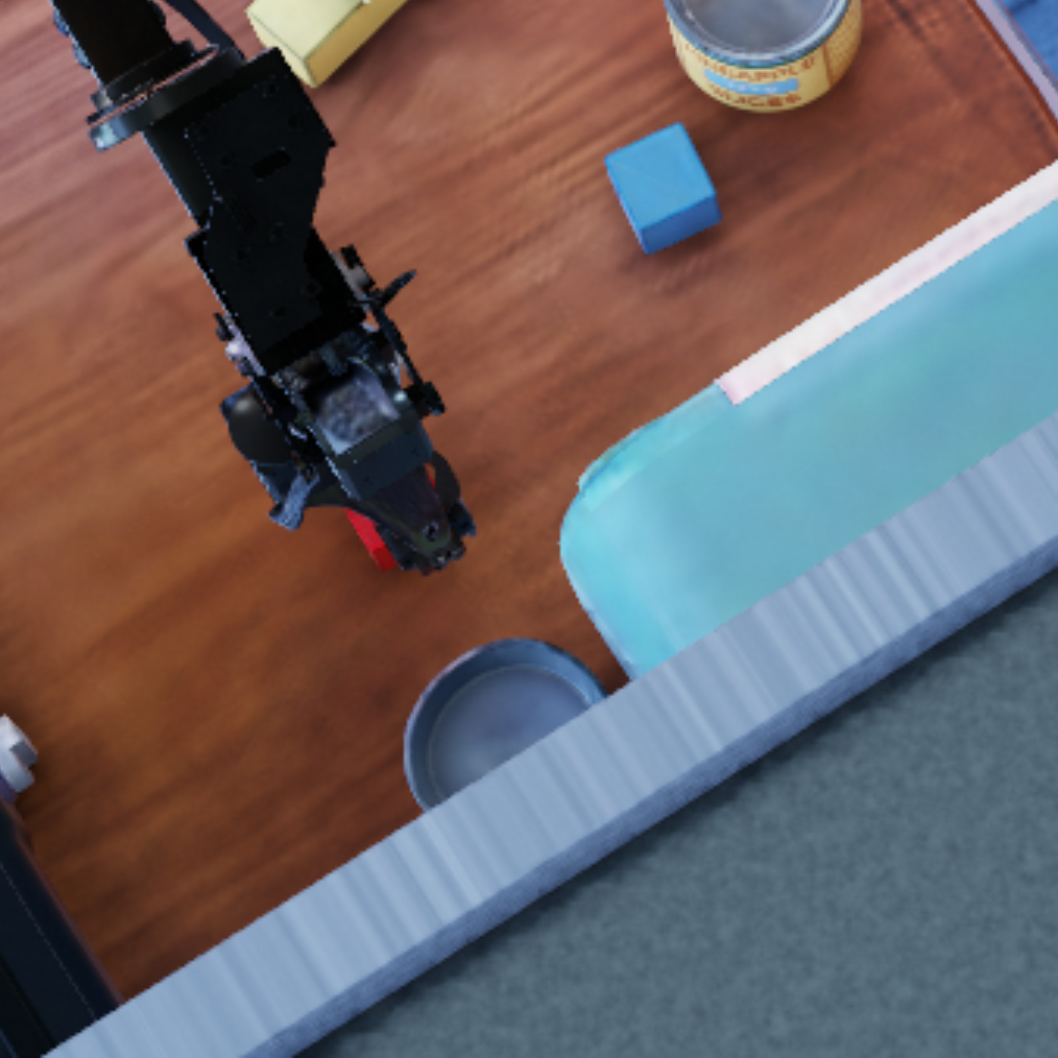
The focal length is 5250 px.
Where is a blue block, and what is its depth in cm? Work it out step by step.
Position in the image: (680, 183)
Edges: (641, 139), (686, 237)
Apparent size = √((686 − 641)² + (237 − 139)²) = 108 px
Real size ≈ 3.7 cm
Depth = focal length × real size / apparent size = 5250 × 3.7 / 108 = 179.9 cm
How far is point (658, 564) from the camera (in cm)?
159.1
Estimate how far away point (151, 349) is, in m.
1.768
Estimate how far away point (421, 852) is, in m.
1.397
